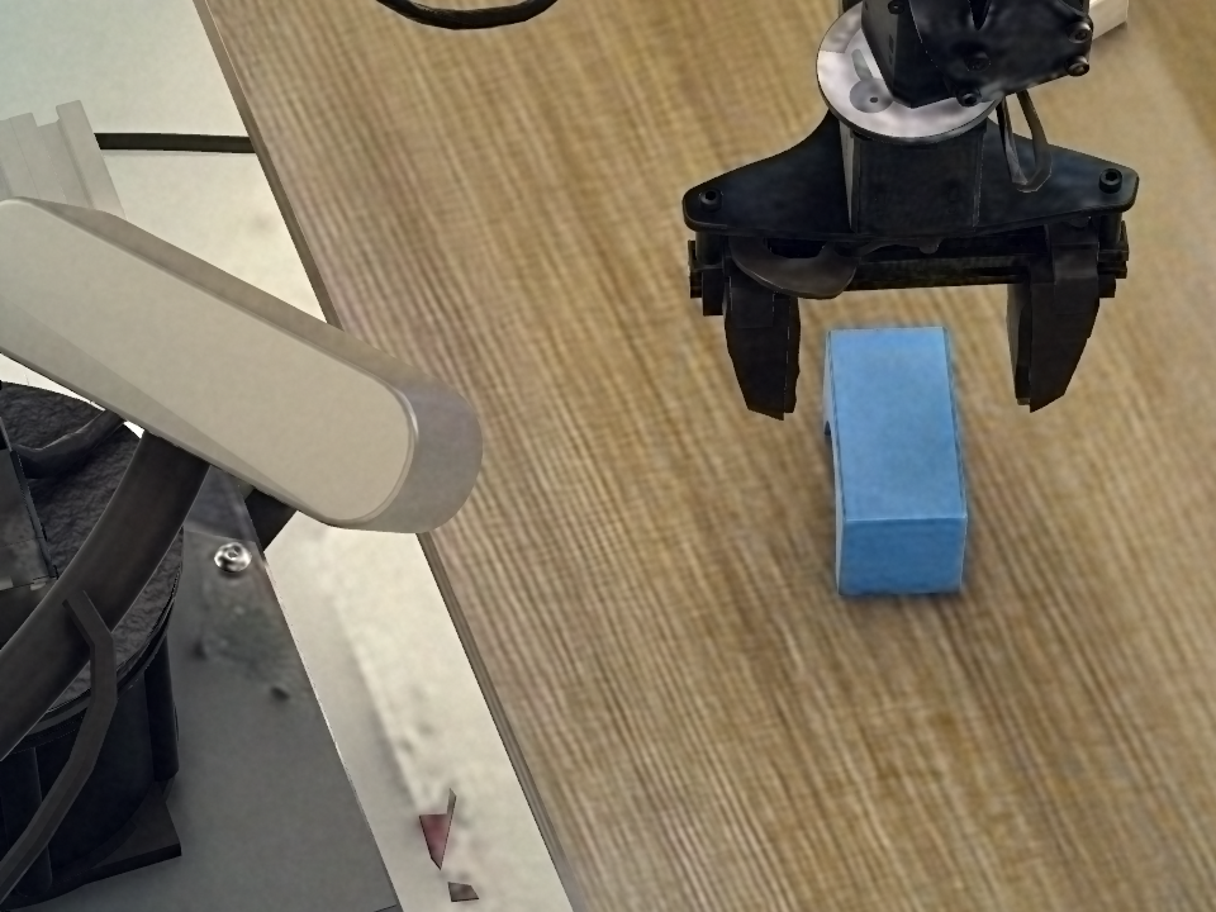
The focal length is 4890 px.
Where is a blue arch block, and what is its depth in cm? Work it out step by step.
Position in the image: (916, 455)
Edge pixels: (883, 329), (905, 593)
Size in pixels = sqrt((905 - 883)^2 + (593 - 329)^2) = 265 px
Physical size ≈ 6.6 cm
Depth = focal length * physical size / size in pixels = 4890 * 6.6 / 265 = 121.8 cm
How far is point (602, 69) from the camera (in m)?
1.285
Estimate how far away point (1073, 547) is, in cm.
119.2
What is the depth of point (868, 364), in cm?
118.6
